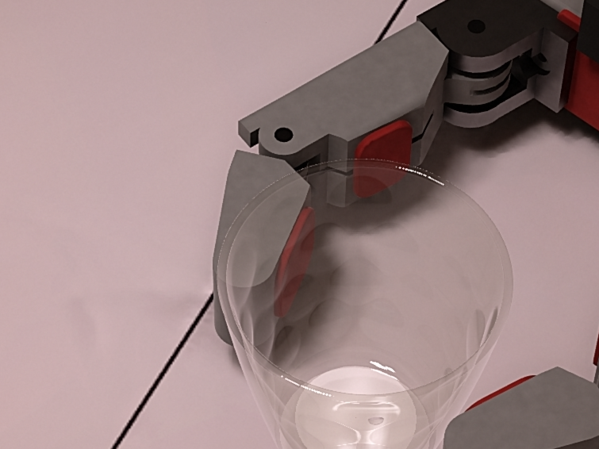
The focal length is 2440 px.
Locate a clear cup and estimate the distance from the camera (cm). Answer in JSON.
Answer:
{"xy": [382, 306], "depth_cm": 75.7}

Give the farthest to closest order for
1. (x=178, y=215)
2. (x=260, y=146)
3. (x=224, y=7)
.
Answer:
1. (x=224, y=7)
2. (x=178, y=215)
3. (x=260, y=146)

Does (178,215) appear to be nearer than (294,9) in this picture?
Yes

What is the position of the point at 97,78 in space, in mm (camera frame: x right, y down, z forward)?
(-71, -51, 855)

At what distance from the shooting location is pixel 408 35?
793 millimetres

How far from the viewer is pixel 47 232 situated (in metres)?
0.816

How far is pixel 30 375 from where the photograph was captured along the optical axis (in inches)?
30.83

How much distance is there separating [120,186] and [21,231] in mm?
38

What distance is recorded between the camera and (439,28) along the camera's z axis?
0.795 meters

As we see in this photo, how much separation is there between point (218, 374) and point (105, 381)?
0.120 feet

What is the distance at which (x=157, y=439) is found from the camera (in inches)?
30.31

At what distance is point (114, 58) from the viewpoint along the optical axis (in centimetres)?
86.1

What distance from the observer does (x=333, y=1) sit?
2.881 feet

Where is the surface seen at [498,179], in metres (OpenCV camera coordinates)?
(0.068, -0.015, 0.832)

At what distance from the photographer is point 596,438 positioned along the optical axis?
70.8 cm

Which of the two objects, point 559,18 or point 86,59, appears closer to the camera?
point 559,18

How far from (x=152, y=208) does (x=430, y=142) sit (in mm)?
96

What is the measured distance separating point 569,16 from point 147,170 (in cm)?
15.3
